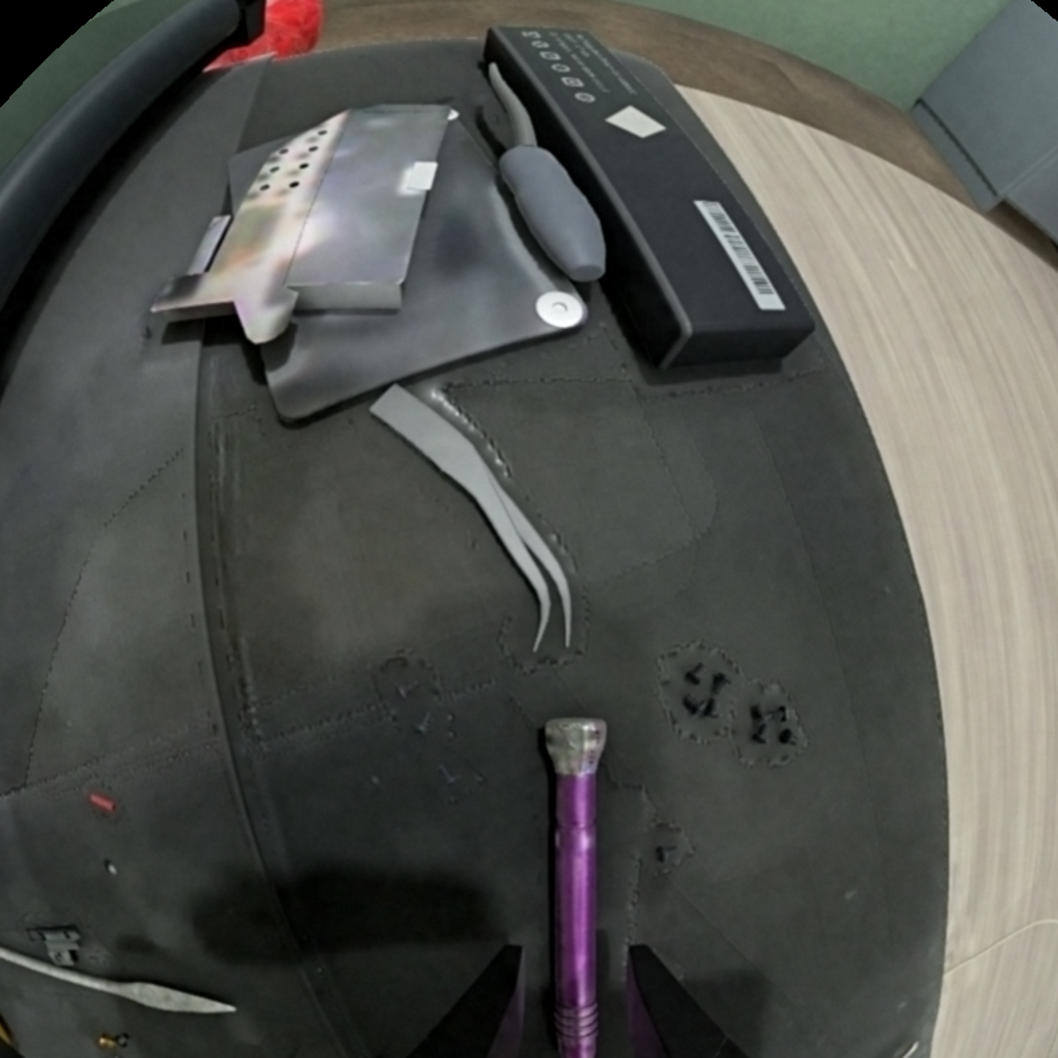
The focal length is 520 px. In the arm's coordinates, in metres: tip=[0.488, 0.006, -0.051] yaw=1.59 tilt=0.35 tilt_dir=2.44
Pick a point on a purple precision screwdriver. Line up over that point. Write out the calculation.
Purple precision screwdriver: at (577, 845)
Going straight down, the gripper lands at: (569, 948)
Error right in the picture ≈ 0.002 m
Error up in the picture ≈ 0.027 m
Picture right, in the arm's axes = (cos(yaw), sin(yaw)) = (cos(1.59), sin(1.59)) = (-0.019, 1.000)
Picture up, in the arm's axes = (-sin(yaw), cos(yaw)) = (-1.000, -0.019)
Move = error right × picture right + error up × picture up = 0.002 × (-0.019, 1.000) + 0.027 × (-1.000, -0.019) = (-0.027, 0.001) m
Target = tip + move = (0.488, 0.006) + (-0.027, 0.001) = (0.461, 0.007) m
Distance to move = √((-0.027)² + 0.001²) = 0.027 m
Lined up before moving (within 0.02 m)? 0.027 ≥ 0.02, so no
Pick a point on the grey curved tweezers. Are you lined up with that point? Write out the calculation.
Grey curved tweezers: at (428, 424)
Going straight down, the gripper lands at: (569, 948)
Error right in the picture ≈ -0.034 m
Error up in the picture ≈ 0.122 m
Picture right, in the arm's axes = (cos(yaw), sin(yaw)) = (cos(1.59), sin(1.59)) = (-0.019, 1.000)
Picture up, in the arm's axes = (-sin(yaw), cos(yaw)) = (-1.000, -0.019)
Move = error right × picture right + error up × picture up = -0.034 × (-0.019, 1.000) + 0.122 × (-1.000, -0.019) = (-0.121, -0.036) m
Target = tip + move = (0.488, 0.006) + (-0.121, -0.036) = (0.367, -0.030) m
Distance to move = √((-0.121)² + (-0.036)²) = 0.126 m
Lined up (within 0.02 m)? 0.126 ≥ 0.02, so no
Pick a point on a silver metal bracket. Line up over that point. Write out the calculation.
Silver metal bracket: at (303, 254)
Going straight down, the gripper lands at: (569, 948)
Error right in the picture ≈ -0.074 m
Error up in the picture ≈ 0.168 m
Picture right, in the arm's axes = (cos(yaw), sin(yaw)) = (cos(1.59), sin(1.59)) = (-0.019, 1.000)
Picture up, in the arm's axes = (-sin(yaw), cos(yaw)) = (-1.000, -0.019)
Move = error right × picture right + error up × picture up = -0.074 × (-0.019, 1.000) + 0.168 × (-1.000, -0.019) = (-0.167, -0.077) m
Target = tip + move = (0.488, 0.006) + (-0.167, -0.077) = (0.321, -0.071) m
Distance to move = √((-0.167)² + (-0.077)²) = 0.184 m
Lined up before moving (within 0.02 m)? 0.184 ≥ 0.02, so no
